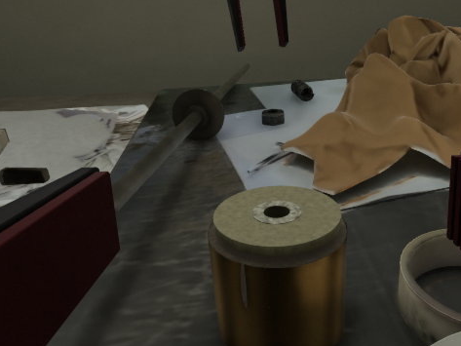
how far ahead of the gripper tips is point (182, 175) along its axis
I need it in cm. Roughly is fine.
34
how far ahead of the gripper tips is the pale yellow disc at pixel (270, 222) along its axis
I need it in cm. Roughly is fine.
9
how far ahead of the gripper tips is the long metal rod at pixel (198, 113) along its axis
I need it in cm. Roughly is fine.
43
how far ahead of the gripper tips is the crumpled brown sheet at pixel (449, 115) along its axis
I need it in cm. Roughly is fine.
38
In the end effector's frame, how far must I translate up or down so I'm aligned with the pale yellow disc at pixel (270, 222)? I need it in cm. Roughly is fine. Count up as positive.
-4
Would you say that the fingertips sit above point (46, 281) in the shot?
yes
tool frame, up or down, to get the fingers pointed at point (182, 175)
down
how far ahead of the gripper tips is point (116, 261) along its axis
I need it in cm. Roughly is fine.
19
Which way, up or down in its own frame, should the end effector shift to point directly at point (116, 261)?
down
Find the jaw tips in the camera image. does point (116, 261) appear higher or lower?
lower
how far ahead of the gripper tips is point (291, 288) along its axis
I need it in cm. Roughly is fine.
7
